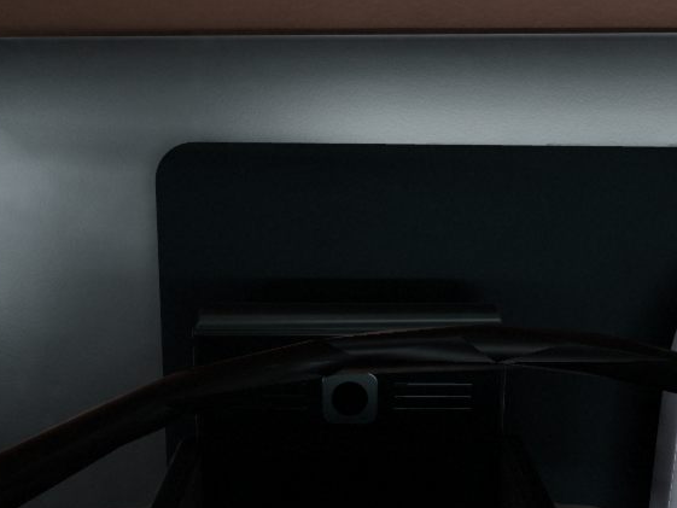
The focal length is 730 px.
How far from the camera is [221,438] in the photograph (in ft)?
0.564

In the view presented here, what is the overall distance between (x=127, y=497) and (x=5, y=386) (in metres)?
0.045

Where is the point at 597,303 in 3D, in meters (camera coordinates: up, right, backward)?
(-0.013, 0.067, -0.187)

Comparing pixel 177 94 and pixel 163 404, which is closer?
pixel 163 404

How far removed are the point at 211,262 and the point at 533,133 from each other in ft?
0.287

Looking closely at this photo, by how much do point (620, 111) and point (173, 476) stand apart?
0.136m

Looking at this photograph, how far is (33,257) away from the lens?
0.625 ft

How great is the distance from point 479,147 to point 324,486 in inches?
3.54

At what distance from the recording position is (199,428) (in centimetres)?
17.2

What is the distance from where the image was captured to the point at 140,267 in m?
0.190

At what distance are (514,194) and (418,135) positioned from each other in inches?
1.11

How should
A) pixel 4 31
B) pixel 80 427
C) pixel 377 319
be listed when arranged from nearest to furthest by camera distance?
pixel 80 427 < pixel 377 319 < pixel 4 31

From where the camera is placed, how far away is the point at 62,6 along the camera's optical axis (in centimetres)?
19.3

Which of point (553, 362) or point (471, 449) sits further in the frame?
point (471, 449)

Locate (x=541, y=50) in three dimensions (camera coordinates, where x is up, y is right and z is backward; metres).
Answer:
(0.050, 0.050, -0.177)

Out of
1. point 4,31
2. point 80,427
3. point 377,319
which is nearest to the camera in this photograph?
point 80,427

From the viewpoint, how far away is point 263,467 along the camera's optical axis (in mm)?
173

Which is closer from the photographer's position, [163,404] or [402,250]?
[163,404]

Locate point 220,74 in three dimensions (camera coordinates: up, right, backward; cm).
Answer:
(4.4, -2.9, -18.0)

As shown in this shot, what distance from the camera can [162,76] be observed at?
18.0 centimetres

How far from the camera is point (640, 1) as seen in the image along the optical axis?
189 mm

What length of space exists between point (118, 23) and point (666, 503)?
0.185 meters

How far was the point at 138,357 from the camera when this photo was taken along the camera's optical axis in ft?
0.642
